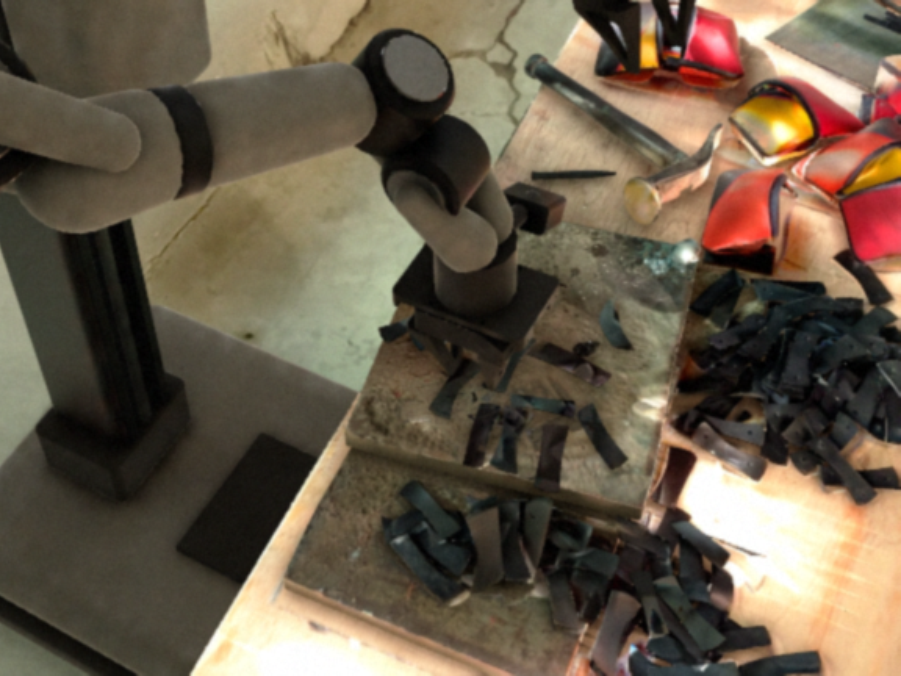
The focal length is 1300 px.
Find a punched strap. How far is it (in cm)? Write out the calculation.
Location: (746, 460)
Edge pixels: (695, 430), (764, 472)
Apparent size = sqrt((764 - 695)^2 + (472 - 430)^2) = 81 px
Physical size: about 6.0 cm
Distance from the camera = focal length * physical size / apparent size = 1300 * 6.0 / 81 = 96.3 cm
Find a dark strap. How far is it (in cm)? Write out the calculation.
Location: (537, 542)
Edge pixels: (523, 585), (541, 497)
Apparent size = sqrt((541 - 523)^2 + (585 - 497)^2) = 90 px
Physical size: about 6.4 cm
Distance from the camera = focal length * physical size / apparent size = 1300 * 6.4 / 90 = 92.4 cm
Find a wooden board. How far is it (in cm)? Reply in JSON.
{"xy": [343, 528], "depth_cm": 96.1}
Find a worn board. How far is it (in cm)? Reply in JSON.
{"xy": [380, 427], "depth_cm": 99.6}
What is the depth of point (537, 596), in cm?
91.6
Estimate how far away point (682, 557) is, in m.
0.93
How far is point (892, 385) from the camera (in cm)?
102.4
